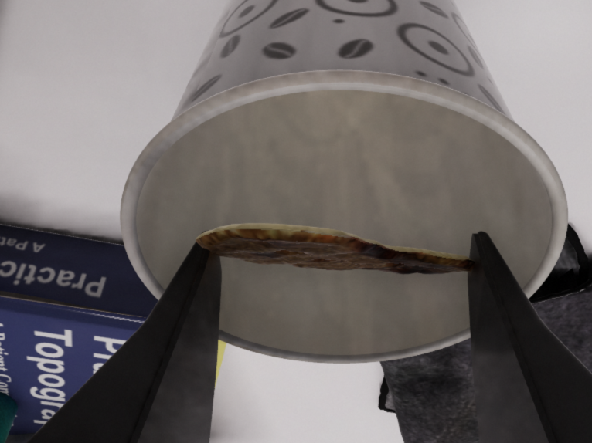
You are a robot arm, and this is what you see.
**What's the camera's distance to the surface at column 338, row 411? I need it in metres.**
0.434 m

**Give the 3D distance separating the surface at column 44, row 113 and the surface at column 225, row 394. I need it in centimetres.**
22.5 cm

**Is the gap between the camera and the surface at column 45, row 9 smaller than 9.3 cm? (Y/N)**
N

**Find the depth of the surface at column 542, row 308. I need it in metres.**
0.313 m

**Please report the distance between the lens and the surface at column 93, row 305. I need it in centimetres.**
29.1 cm

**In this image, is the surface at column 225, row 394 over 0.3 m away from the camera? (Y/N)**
Y

